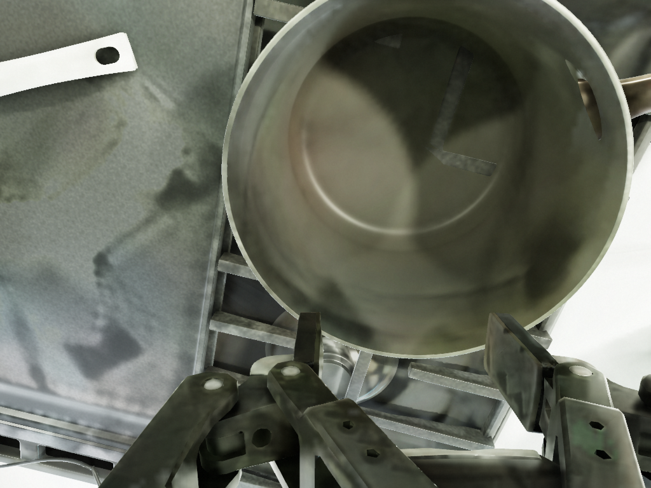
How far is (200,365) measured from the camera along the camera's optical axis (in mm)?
400

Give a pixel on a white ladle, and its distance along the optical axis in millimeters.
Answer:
(37, 76), 292 millimeters

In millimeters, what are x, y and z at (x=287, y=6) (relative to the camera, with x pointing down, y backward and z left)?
(-140, -275, 23)

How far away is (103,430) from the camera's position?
453 mm

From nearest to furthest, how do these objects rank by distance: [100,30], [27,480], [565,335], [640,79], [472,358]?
1. [640,79]
2. [100,30]
3. [565,335]
4. [472,358]
5. [27,480]

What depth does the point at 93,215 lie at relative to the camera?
35.3cm

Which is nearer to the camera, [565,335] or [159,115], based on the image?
[159,115]

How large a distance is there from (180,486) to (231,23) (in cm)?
27.3

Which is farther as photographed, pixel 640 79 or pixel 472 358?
pixel 472 358

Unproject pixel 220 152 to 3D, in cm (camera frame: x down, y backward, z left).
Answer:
(-6.3, -32.4, 7.3)

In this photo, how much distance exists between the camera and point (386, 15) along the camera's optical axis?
24.7 centimetres

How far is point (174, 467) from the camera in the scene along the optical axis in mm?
85

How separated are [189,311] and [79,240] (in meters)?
0.100

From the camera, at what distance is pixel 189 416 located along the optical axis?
0.322ft

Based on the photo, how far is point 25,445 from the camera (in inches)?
18.69

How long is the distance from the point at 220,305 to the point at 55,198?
149 millimetres

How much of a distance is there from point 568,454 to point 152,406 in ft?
1.366

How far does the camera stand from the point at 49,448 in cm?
49.0

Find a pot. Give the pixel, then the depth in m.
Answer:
[555,194], 0.242 m
